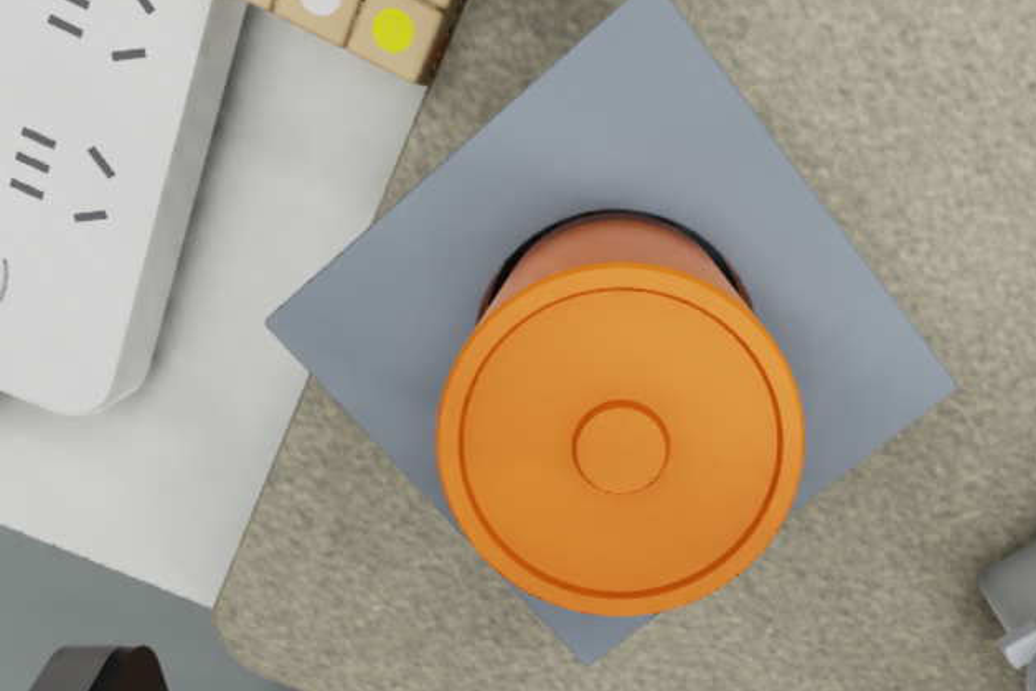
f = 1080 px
Judging by the image, how wide do you think the orange cylinder located at 563,485 is?
[A] 49 millimetres
[B] 74 millimetres
A
How far into the scene is the orange cylinder located at 563,485, counting from the camera?
[A] 144 millimetres
[B] 74 millimetres
A
